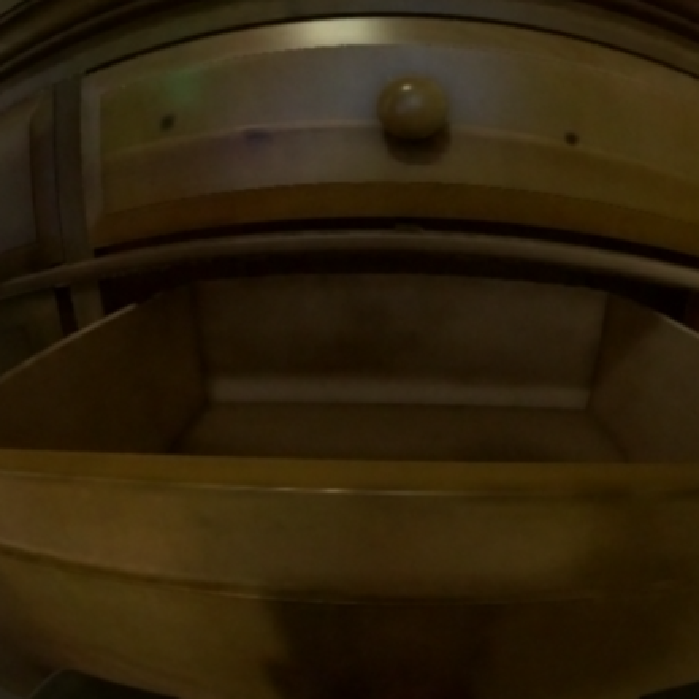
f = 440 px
[request] From where this photo was taken, how far away is the drawer at [593, 141]?
[reply] 259 mm from the camera.
[request] Point [468, 398] is how far from the camera?
[reply] 483 mm.
[request] Compare point [68, 320] with point [596, 97]: which one is closer to the camera?
[reply] Looks like point [596, 97].
[request] Which one is more distant from the lens: point [21, 164] or point [332, 262]?
[reply] I think point [332, 262].
